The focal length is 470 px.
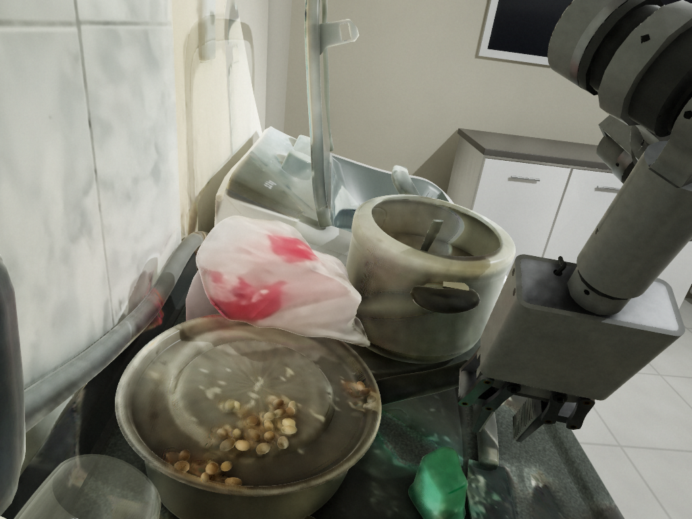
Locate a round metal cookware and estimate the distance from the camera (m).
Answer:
(201, 407), 0.384 m

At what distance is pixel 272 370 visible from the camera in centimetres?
43.9

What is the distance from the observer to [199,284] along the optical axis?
0.514 m

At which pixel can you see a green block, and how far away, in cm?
[441, 482], 38.6 cm

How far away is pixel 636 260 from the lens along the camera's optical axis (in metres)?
0.240

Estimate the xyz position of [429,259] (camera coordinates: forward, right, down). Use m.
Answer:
(0.501, 0.089, 0.000)

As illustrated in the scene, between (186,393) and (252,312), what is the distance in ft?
0.334

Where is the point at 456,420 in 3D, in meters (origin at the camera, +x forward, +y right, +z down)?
(0.514, 0.121, 0.177)

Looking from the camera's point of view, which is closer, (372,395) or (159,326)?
(372,395)

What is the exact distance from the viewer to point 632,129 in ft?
0.959

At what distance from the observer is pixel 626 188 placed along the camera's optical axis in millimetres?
233

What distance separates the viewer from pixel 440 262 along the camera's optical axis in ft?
1.639

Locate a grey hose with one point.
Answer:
(42, 399)

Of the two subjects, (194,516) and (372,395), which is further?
(372,395)

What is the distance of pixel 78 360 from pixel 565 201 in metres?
2.170

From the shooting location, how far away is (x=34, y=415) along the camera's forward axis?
30.6cm

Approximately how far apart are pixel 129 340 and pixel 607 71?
17.71 inches

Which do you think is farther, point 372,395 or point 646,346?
point 372,395

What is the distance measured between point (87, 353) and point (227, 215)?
0.353 m

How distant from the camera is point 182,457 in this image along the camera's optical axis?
0.335m
